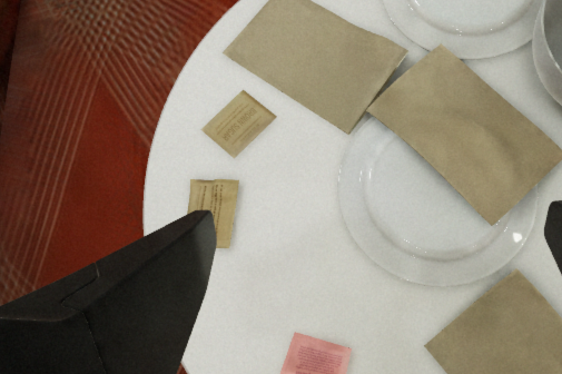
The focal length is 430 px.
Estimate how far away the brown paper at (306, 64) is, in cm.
48.0
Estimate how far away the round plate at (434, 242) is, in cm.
39.7
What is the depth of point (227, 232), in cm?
41.5
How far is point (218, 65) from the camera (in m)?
0.464
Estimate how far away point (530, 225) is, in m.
0.397
